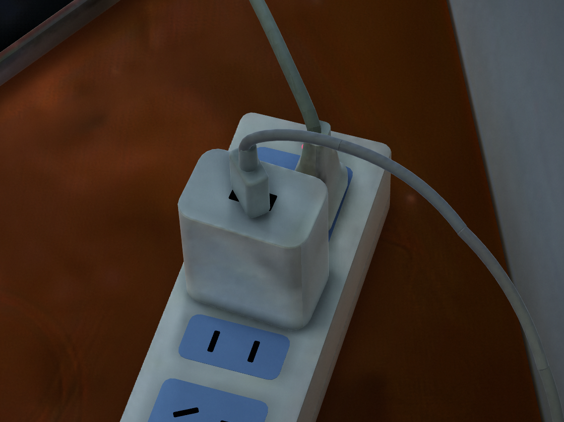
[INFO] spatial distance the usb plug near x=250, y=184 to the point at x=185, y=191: 1 inch
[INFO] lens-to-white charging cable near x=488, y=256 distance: 24 inches
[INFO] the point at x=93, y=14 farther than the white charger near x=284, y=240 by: 6 inches
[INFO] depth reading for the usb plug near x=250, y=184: 25 inches
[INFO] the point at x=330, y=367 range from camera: 28 inches
